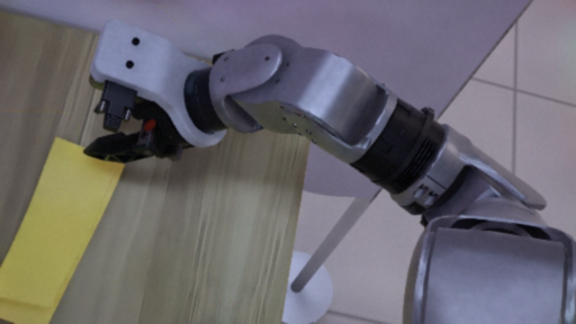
- nearer item, pixel column 506, row 289 vs pixel column 38, row 204: Pixel column 506, row 289.
- distance camera to pixel column 371, row 239: 1559 mm.
- measured depth of pixel column 251, row 71: 553 mm.
- dist pixel column 38, row 204 to pixel column 371, row 239: 975 mm.
- pixel column 151, row 280 distance from viewpoint: 659 mm.
- depth at pixel column 215, row 177: 714 mm.
- pixel column 506, row 289–pixel column 251, row 71 distance: 263 mm.
